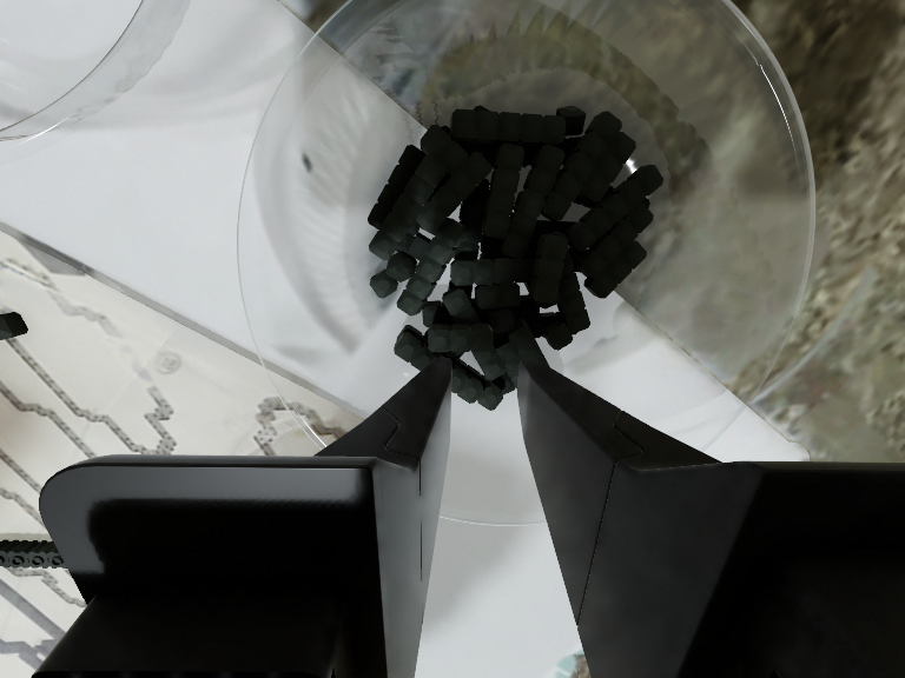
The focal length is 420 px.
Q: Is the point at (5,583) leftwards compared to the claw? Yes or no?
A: yes
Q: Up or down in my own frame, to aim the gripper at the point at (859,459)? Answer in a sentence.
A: For pointing at the point at (859,459), the required vertical shift in the tool frame is down.
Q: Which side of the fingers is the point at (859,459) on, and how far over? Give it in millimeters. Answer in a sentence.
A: The side offset from the fingertips to the point at (859,459) works out to 195 mm to the right.
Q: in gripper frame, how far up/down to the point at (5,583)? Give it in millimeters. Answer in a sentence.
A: In the end effector's frame, the vertical correction needed to align with the point at (5,583) is 116 mm down.
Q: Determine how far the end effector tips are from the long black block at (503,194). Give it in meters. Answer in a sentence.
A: The distance from the fingertips to the long black block at (503,194) is 0.067 m.
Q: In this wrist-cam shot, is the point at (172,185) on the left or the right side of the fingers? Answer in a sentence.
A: To center on the point at (172,185), the arm must translate left.
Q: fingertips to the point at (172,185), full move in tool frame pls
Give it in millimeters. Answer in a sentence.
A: The TCP reaches the point at (172,185) after a tool-frame translation of 106 mm to the left, 44 mm up and 61 mm forward.
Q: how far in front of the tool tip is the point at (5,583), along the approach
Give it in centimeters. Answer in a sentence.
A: To be level with the point at (5,583), the gripper must still advance 2.5 cm.
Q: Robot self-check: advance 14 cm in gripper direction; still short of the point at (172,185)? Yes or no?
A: no
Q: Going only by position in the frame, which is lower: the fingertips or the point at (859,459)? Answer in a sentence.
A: In the frame, the point at (859,459) appears lower than the fingertips.
